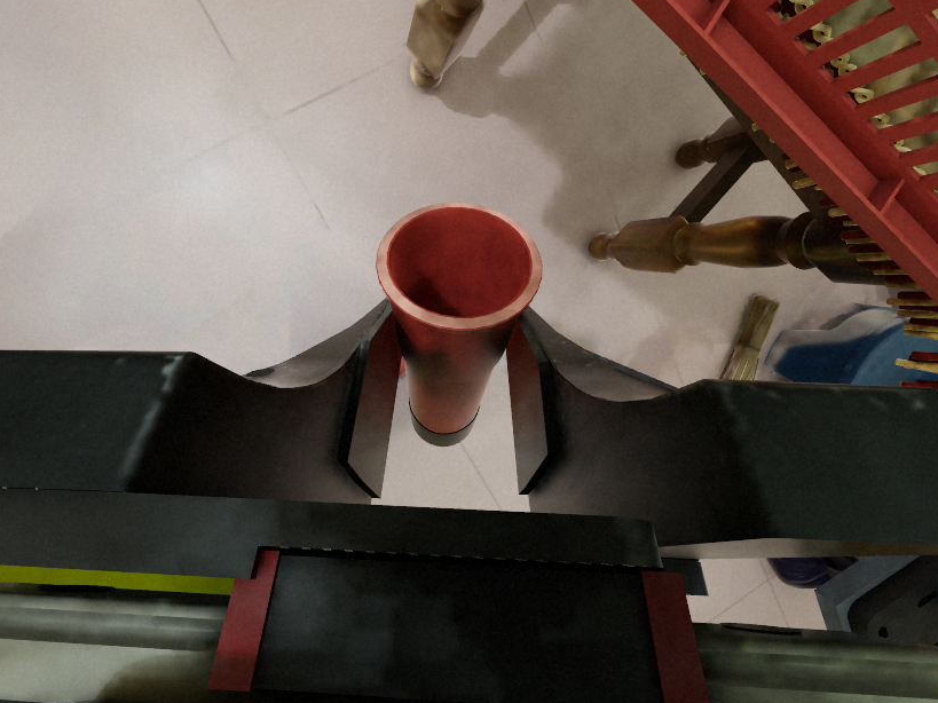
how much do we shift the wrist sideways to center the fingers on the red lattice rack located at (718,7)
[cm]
9.4 centimetres to the right
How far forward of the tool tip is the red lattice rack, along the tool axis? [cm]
approx. 9.9 centimetres
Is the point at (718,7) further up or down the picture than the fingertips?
up
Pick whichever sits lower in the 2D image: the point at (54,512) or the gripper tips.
the point at (54,512)
